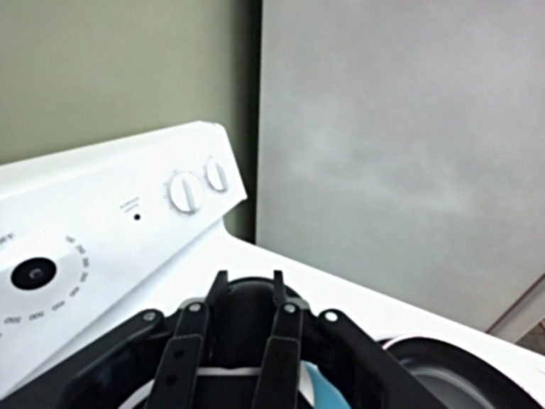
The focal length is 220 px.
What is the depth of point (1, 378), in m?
0.16
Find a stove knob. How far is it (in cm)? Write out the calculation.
Pixel: (185, 184)
Edge pixels: (185, 174), (185, 210)
Size in the image = 210 - 174 = 36 px
Actual size ≈ 4.9 cm
Depth = focal length × actual size / size in the image = 220 × 4.9 / 36 = 29.9 cm
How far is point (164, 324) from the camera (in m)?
0.10
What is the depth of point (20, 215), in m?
0.17
